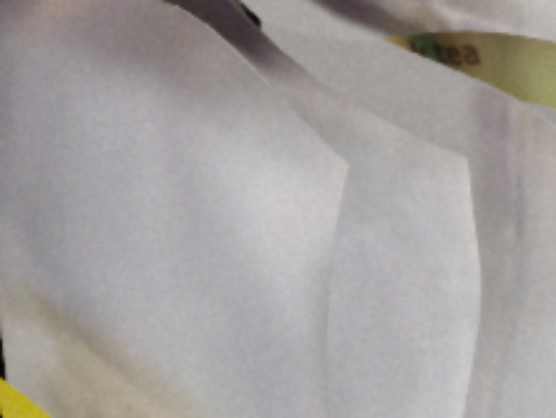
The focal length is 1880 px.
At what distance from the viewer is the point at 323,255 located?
0.115m

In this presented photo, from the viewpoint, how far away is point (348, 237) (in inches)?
4.84

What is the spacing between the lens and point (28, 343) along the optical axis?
14.7 cm

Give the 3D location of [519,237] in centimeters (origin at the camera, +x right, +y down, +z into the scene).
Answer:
(1.6, 0.2, 12.3)

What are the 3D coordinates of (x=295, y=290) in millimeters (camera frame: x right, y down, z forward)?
(1, 5, 116)

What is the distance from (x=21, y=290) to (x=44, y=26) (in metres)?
0.023

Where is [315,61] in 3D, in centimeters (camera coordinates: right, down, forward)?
(0.3, -1.1, 13.7)

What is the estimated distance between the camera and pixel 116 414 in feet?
0.457

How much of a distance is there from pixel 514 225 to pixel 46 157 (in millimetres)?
32

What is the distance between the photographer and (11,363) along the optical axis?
15.4cm

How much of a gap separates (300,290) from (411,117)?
1.9cm

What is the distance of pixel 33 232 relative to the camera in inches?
5.23

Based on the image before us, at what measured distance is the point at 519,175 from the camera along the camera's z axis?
0.400ft

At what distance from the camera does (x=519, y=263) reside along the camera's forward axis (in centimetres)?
12.3

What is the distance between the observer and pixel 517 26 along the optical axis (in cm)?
12.0
